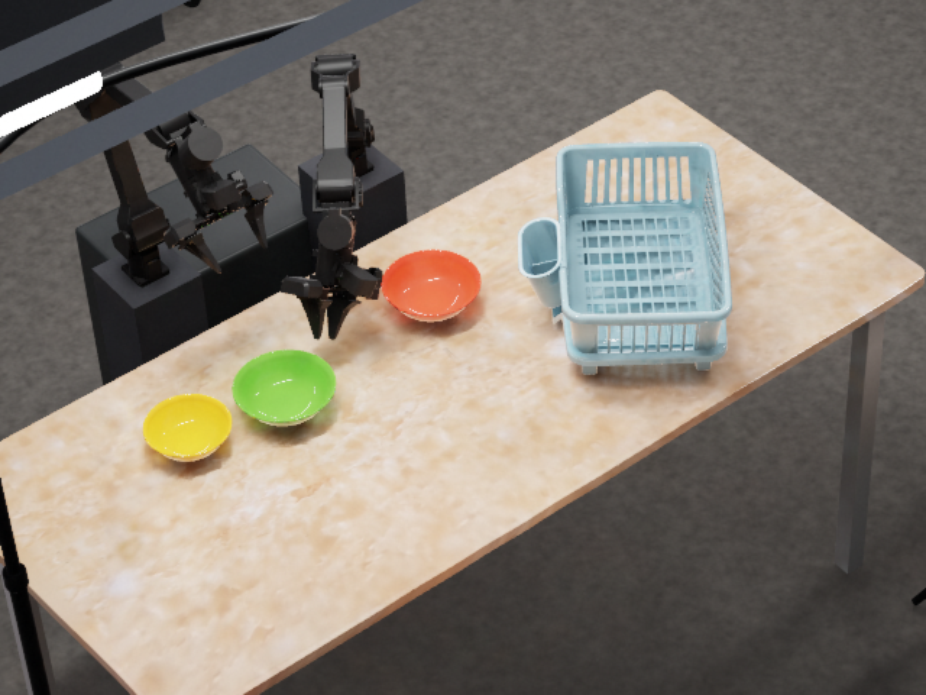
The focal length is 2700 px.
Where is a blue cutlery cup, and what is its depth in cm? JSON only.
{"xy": [533, 261], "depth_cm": 460.5}
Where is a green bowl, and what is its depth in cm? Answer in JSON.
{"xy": [288, 388], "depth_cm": 451.0}
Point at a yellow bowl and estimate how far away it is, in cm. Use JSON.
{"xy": [180, 427], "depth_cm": 445.4}
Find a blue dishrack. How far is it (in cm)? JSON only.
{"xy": [657, 252], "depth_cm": 468.0}
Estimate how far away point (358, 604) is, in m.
4.167
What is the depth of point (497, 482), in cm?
434.7
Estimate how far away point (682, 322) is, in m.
4.343
